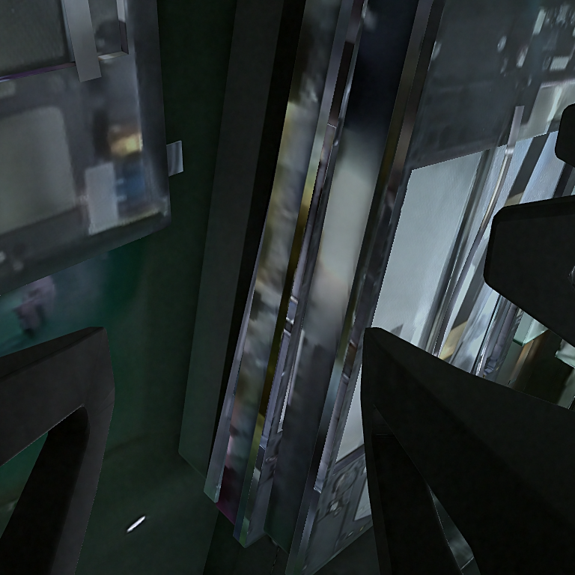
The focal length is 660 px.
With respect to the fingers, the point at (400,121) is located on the right.
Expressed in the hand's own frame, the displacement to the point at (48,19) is 2 inches left, 2 inches up and 4 inches forward.
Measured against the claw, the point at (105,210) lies left.
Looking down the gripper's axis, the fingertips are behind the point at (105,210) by 4 inches.
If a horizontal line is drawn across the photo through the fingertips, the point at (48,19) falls above it.
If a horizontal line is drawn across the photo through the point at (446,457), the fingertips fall above it.
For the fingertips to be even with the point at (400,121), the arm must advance 4 inches.
